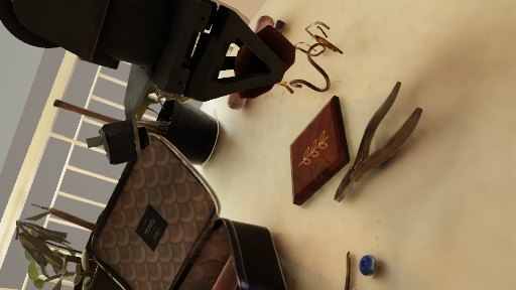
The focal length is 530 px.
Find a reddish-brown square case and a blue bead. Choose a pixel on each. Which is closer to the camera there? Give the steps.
Reddish-brown square case: at (312, 157), depth ≈ 46.6 cm
Blue bead: at (365, 263), depth ≈ 35.3 cm
Compare the depths: 35.3 < 46.6
Closer to the camera: blue bead
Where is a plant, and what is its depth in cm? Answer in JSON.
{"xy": [39, 251], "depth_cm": 64.5}
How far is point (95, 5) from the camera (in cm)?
32.8
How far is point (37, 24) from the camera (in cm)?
31.8
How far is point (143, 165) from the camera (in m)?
0.56
